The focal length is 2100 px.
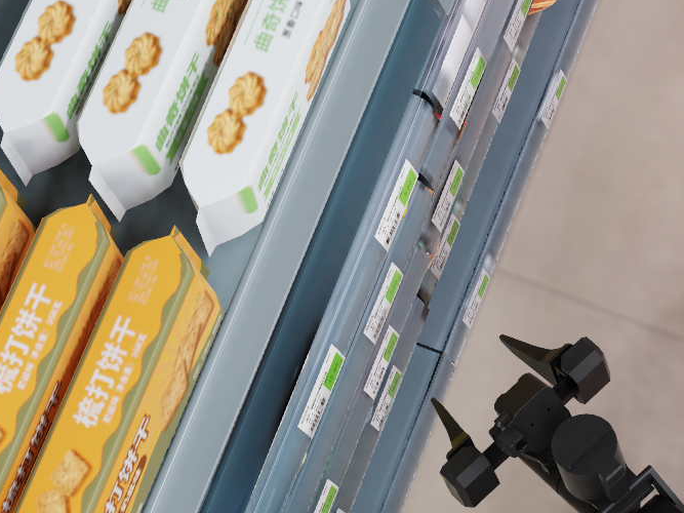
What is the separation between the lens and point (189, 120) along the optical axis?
135.4 cm

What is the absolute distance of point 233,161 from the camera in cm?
128.9

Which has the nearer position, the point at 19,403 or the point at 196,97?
the point at 19,403

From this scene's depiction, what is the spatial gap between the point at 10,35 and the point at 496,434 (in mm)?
658

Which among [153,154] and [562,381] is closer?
[153,154]

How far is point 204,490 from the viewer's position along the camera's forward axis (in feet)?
4.473

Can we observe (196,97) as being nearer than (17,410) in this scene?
No

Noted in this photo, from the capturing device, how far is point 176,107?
132.5cm

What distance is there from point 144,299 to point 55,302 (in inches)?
2.09

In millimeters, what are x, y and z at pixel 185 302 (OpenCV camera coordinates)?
(-94, 27, 1261)

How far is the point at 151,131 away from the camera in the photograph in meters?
1.297

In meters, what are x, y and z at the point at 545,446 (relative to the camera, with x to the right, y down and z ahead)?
(0.183, 0.171, 1.889)

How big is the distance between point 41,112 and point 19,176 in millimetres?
71

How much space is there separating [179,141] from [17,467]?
240mm

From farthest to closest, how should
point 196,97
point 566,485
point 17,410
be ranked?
1. point 566,485
2. point 196,97
3. point 17,410

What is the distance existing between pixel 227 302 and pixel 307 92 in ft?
0.474

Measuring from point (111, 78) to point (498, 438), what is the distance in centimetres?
67.9

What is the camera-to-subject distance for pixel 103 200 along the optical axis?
1373 millimetres

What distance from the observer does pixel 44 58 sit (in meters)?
1.310

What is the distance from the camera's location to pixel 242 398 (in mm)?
1379

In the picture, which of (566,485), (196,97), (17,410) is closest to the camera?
(17,410)

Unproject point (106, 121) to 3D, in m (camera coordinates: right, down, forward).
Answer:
(-0.146, -0.083, 1.298)

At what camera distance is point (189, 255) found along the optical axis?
51.52 inches
